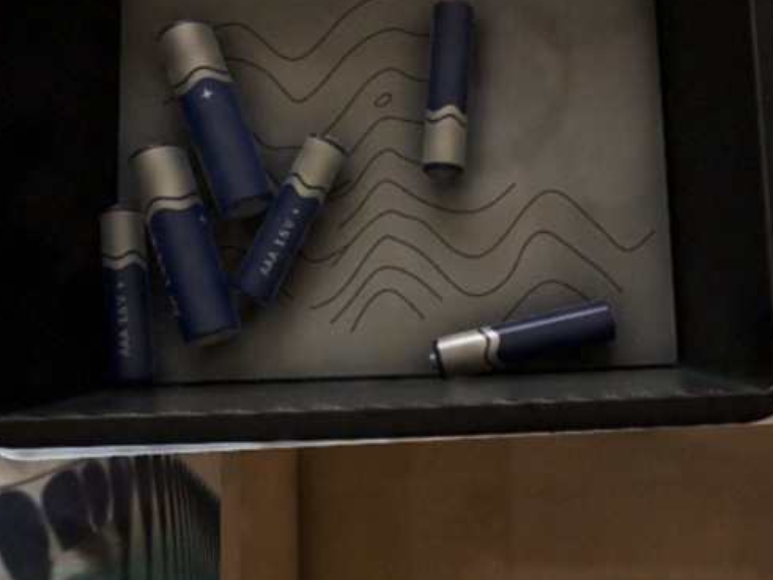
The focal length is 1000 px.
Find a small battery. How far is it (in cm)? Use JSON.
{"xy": [315, 174], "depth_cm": 24.2}
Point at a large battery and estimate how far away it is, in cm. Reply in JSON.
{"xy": [202, 63], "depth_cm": 24.3}
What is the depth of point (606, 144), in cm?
24.9
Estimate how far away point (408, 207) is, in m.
0.250
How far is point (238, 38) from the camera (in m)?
0.258
